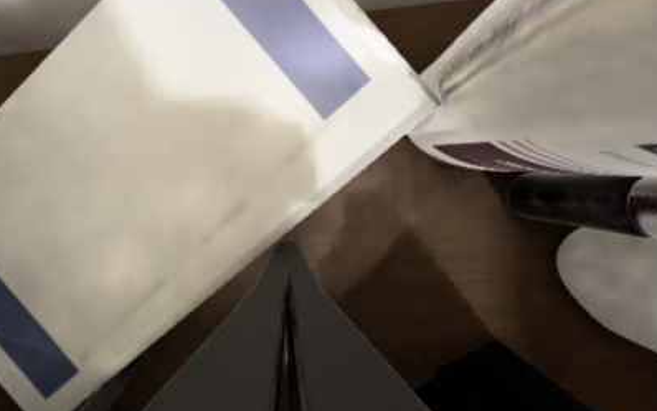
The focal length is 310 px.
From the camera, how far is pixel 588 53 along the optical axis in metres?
0.050

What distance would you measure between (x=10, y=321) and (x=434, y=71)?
0.167m

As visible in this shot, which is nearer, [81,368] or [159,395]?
[159,395]

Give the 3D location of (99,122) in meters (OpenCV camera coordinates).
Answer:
(-0.076, -0.027, 0.085)

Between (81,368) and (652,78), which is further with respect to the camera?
(81,368)

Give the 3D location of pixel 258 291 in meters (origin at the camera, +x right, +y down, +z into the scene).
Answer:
(-0.019, 0.020, 0.072)

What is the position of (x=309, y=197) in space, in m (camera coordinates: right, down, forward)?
(-0.009, -0.004, 0.095)

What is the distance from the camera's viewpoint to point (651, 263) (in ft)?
0.395

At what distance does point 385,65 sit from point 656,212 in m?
0.079

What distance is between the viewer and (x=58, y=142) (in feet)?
0.277

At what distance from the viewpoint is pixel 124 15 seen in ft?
0.262

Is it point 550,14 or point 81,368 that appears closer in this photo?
point 550,14

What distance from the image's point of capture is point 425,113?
0.093 metres

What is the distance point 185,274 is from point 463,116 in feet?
0.313

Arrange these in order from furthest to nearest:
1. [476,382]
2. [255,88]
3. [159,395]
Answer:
[476,382]
[255,88]
[159,395]

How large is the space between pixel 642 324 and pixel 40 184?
21.1 cm

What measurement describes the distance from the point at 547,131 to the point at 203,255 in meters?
0.094

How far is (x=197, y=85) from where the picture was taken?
8.6cm

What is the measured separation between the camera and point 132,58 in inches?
3.24

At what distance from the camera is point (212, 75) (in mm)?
86

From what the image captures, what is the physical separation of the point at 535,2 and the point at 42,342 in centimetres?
16.5

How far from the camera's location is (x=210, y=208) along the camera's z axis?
93mm

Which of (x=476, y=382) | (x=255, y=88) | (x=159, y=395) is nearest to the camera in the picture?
(x=159, y=395)
